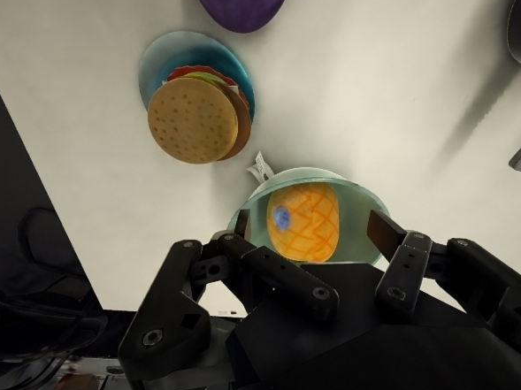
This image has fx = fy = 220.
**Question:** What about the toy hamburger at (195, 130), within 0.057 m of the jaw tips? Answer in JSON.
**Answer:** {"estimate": false}

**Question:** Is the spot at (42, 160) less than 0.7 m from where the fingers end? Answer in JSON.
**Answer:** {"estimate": true}

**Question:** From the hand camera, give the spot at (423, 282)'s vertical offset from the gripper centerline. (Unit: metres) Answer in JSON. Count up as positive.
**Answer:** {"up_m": -0.239}

